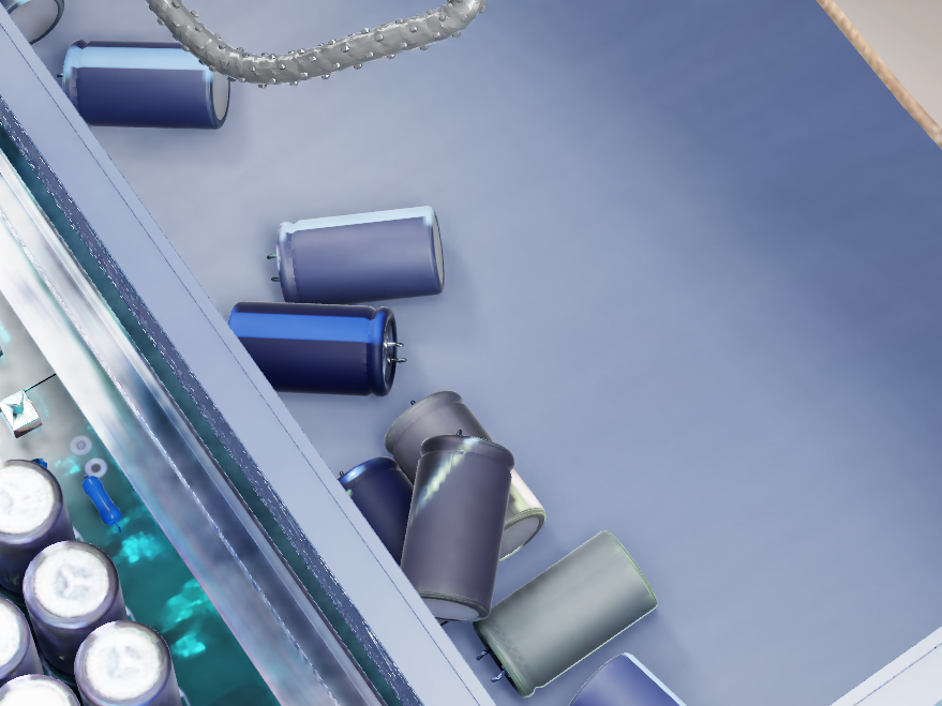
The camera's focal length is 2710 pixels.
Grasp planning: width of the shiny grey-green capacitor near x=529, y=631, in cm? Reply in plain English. It's about 3.5 cm across.
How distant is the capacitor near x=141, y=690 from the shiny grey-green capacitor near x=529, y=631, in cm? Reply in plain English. About 14.3 cm, straight-line.
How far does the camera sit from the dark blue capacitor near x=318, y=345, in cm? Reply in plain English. It's roughly 104.5 cm from the lens.
